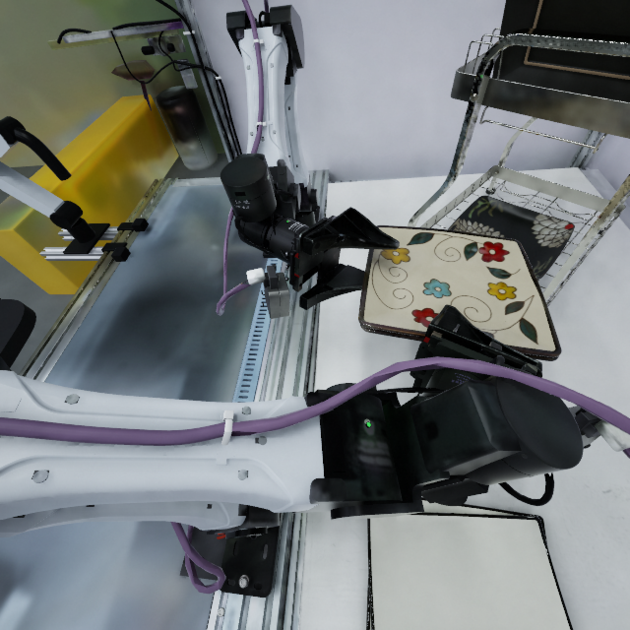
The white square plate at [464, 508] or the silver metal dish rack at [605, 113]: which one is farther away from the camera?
The white square plate.

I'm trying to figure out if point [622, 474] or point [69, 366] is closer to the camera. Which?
Point [622, 474].

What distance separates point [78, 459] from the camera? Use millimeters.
Around 137 millimetres.

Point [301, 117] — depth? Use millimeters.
Around 868 millimetres.

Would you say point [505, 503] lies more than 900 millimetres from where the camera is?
Nope.

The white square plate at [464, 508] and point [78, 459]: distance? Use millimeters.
Around 458 millimetres.

